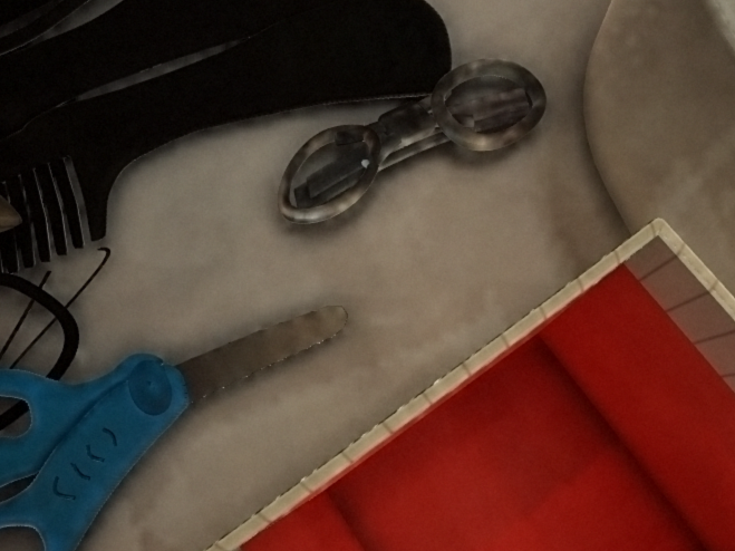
[INFO] the blue scissors at [142, 395] distance from viewpoint: 15.5 cm.
[INFO] 3D distance between the black comb at [307, 57] and the blue scissors at [142, 395]: 10.5 cm.
[INFO] the hair tie at [44, 299] camera range: 16.7 cm.
[INFO] the point at [242, 382] depth estimate: 16.2 cm.
[INFO] the black comb at [307, 57] depth estimate: 17.9 cm.
[INFO] depth reading for the point at [485, 176]: 16.9 cm.
